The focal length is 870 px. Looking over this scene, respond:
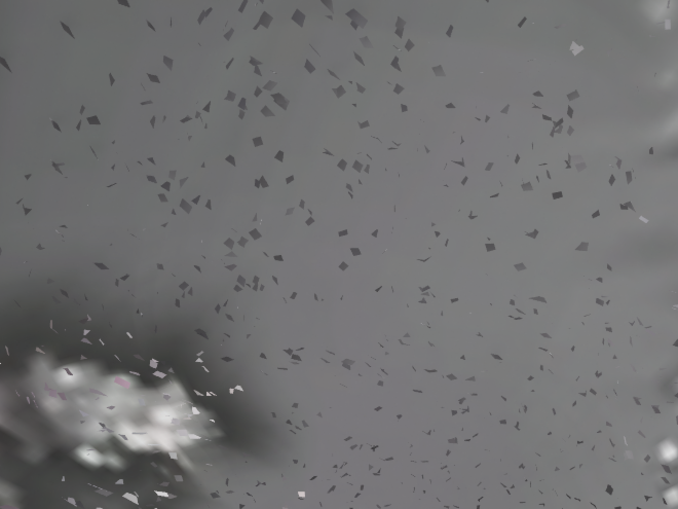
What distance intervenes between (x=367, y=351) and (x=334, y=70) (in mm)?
31

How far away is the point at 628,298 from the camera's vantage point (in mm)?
76

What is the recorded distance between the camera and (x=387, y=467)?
85 millimetres

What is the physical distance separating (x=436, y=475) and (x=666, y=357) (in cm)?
2.5

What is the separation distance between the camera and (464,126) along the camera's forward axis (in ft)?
0.22

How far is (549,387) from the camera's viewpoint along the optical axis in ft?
0.28

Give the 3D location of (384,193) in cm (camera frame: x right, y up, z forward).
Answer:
(0.4, 0.5, 7.1)

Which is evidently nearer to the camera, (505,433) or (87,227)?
(87,227)

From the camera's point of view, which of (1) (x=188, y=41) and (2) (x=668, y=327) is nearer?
(1) (x=188, y=41)

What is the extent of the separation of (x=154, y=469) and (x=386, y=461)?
0.077ft

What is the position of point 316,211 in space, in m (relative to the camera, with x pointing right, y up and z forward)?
(-0.002, 0.004, 0.071)

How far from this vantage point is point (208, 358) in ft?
0.26

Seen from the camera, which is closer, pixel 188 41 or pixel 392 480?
pixel 188 41

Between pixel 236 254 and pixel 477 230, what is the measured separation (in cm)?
2.0

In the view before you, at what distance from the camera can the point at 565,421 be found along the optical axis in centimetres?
8.5

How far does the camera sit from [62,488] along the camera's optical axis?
0.07 meters

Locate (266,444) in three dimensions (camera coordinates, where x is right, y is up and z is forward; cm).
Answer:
(-0.7, -1.8, 8.1)

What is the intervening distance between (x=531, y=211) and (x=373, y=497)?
0.03 metres

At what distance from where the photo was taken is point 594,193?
0.228ft

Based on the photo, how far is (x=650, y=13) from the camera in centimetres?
5.7
